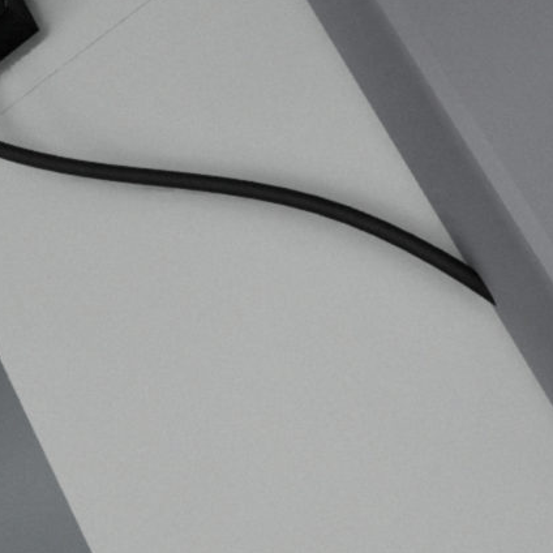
Query: Distance of the spot at (385, 88) from the lens?
Result: Maybe 8.2 cm.
Query: Report the point-to-point distance between the spot at (424, 188) and the spot at (385, 88).
Result: Around 3.4 cm.
Query: How far from the spot at (168, 178) is the spot at (364, 85)?
Result: Straight line: 7.9 cm.
